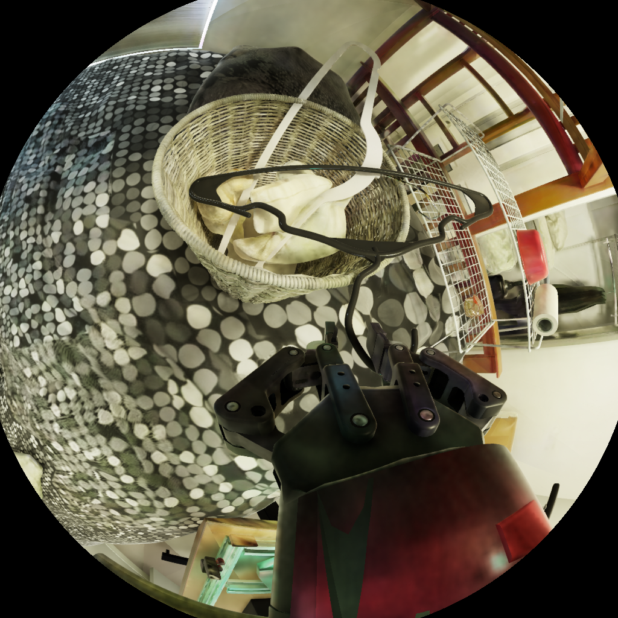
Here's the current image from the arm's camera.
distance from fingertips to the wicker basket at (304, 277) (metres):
0.055
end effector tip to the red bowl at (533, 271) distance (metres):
0.417
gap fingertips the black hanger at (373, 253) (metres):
0.074
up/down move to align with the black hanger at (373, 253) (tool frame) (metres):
0.055 up
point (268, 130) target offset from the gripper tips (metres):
0.095 left, 0.229 up, 0.176 forward
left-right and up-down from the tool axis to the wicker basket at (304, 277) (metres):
0.035 left, 0.039 up
